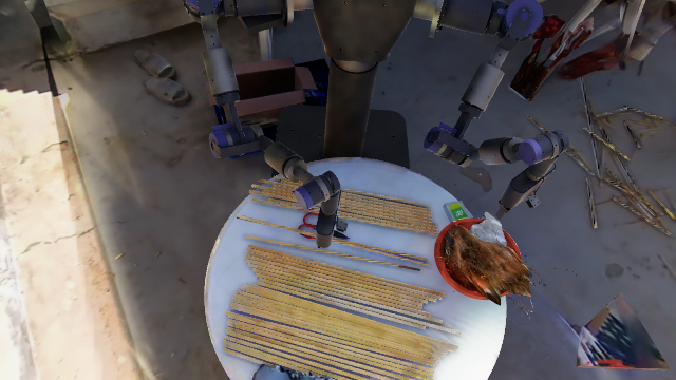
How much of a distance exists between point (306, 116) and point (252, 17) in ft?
2.705

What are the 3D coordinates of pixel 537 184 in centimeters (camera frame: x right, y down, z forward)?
(52.9, -1.5, 129.9)

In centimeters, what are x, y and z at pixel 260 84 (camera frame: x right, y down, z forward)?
(-39.7, -53.7, 249.8)

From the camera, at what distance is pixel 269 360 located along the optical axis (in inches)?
52.12

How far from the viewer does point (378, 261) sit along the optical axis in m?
1.502

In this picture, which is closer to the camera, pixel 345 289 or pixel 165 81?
pixel 345 289

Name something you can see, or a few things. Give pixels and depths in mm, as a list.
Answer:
- grey slipper (166,87): 2665 mm
- red plastic tub (468,224): 1508 mm

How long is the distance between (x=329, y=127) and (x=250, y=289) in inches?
27.37

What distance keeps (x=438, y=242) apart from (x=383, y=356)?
0.365 meters

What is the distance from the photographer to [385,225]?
61.77 inches

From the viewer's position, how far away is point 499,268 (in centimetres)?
140.9

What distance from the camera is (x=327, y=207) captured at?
1.289 metres

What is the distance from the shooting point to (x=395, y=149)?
2117 millimetres

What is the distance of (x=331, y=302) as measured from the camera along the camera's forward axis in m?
1.422

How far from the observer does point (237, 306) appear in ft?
4.584

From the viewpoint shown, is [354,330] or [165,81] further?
[165,81]

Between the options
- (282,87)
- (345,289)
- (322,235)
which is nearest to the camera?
(322,235)

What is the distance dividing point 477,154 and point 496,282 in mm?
368
